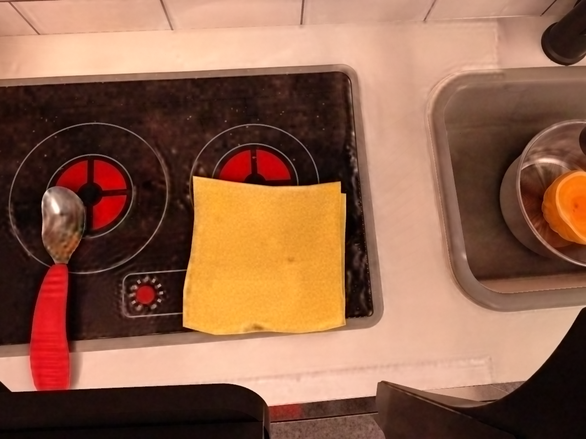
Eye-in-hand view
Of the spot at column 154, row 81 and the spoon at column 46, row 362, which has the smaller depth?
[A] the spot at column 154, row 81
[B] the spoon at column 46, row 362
[B] the spoon at column 46, row 362
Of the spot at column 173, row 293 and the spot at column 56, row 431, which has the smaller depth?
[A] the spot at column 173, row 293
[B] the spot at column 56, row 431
[B] the spot at column 56, row 431
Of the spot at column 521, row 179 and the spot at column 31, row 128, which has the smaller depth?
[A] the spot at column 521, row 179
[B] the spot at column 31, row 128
[B] the spot at column 31, row 128
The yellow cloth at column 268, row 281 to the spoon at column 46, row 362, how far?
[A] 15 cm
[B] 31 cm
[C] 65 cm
[A] 15 cm
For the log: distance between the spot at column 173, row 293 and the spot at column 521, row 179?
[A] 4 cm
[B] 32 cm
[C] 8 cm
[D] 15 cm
[B] 32 cm
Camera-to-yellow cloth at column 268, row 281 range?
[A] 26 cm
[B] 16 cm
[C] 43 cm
[A] 26 cm
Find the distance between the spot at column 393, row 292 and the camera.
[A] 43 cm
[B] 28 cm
[B] 28 cm
